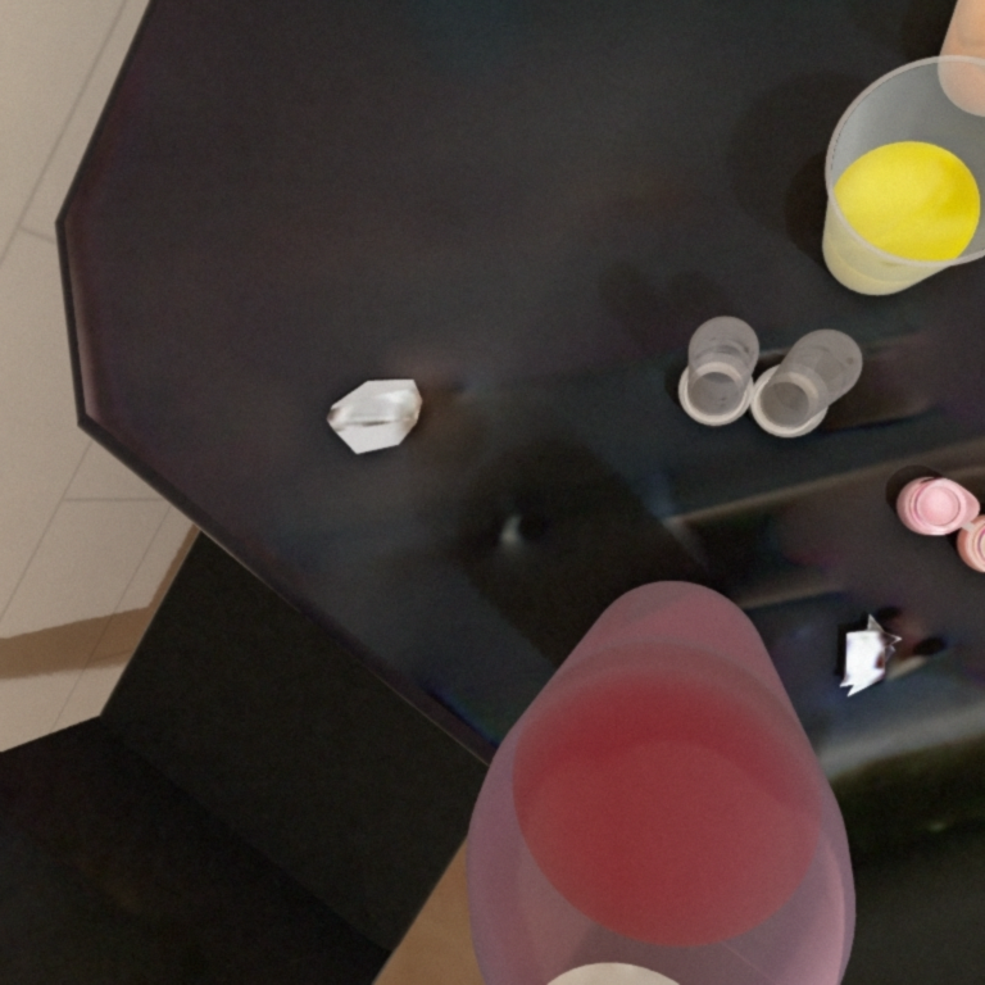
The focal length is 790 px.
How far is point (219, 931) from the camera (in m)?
0.61
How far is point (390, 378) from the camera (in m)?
0.40
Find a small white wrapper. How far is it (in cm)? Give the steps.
Pixel: (857, 656)
Edges: (848, 696), (877, 623)
Size in pixels = √((877 - 848)² + (696 - 623)²) = 79 px
Actual size ≈ 3.4 cm
Distance from the camera = focal length · actual size / size in pixels = 790 · 3.4 / 79 = 34.0 cm
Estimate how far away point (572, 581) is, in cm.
37.8
